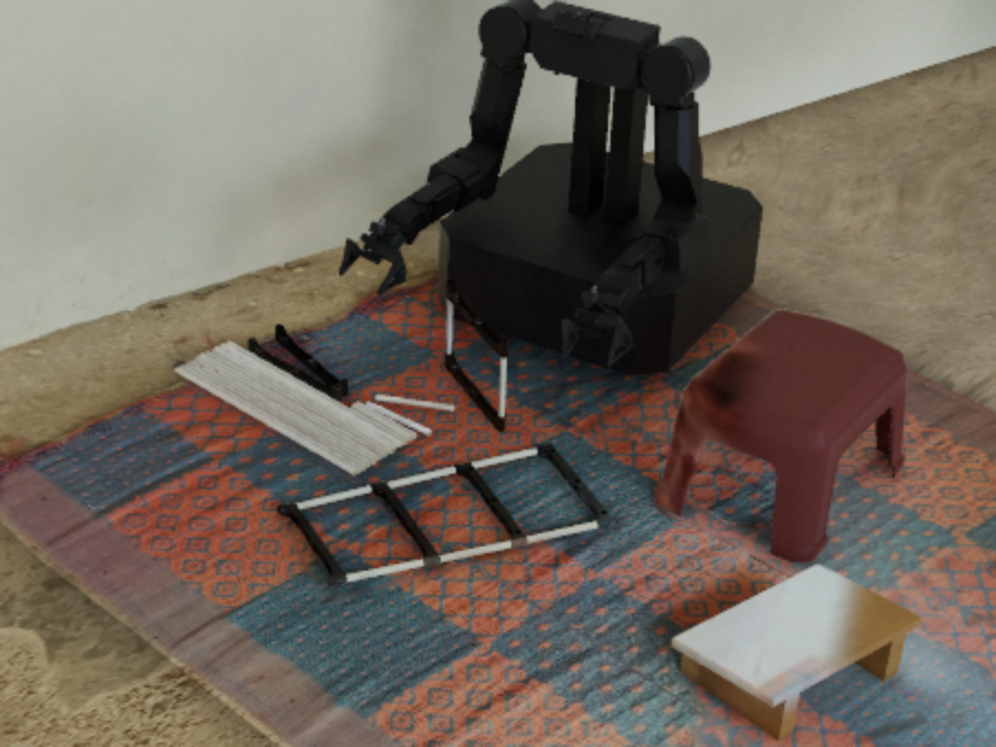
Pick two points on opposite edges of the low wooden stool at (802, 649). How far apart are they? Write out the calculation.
Actual size: about 38.5 cm
Edges: (714, 695), (894, 602)
Size in pixels = sqrt((894 - 714)^2 + (695 - 602)^2) = 203 px
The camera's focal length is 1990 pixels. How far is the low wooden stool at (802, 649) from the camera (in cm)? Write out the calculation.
Distance from the camera = focal length * actual size / size in pixels = 1990 * 38.5 / 203 = 377.4 cm
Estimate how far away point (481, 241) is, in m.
4.547
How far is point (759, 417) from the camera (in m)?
3.874
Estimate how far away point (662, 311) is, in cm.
439.2
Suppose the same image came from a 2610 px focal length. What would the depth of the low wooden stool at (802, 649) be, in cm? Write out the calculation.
Distance from the camera = focal length * actual size / size in pixels = 2610 * 38.5 / 203 = 495.0 cm
